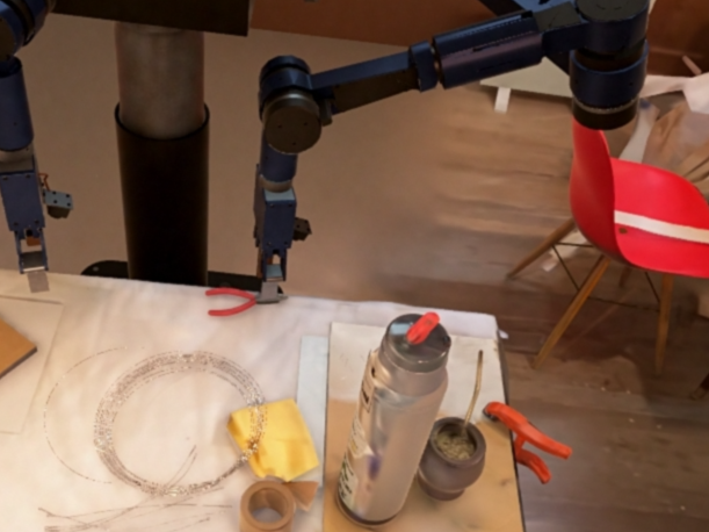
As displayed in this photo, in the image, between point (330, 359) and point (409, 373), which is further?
point (330, 359)

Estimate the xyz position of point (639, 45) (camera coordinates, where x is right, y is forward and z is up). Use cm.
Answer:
(30.4, 87.9, 23.4)

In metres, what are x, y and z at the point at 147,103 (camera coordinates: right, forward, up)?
(-0.325, 1.249, 0.254)

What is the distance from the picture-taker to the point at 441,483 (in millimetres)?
934

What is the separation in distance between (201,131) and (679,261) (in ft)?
4.525

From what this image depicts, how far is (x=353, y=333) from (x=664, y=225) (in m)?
1.382

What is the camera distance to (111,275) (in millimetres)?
1861

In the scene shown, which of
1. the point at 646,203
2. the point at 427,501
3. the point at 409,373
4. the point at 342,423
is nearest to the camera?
the point at 409,373

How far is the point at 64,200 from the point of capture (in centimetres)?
93.6

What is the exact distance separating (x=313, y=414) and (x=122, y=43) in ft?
2.047

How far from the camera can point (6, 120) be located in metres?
0.813

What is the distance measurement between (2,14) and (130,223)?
717 mm

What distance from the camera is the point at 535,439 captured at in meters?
1.040

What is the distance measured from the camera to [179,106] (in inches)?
49.79

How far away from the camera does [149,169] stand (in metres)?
1.326

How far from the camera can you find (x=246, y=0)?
1108mm

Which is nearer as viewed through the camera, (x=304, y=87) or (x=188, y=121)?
(x=304, y=87)
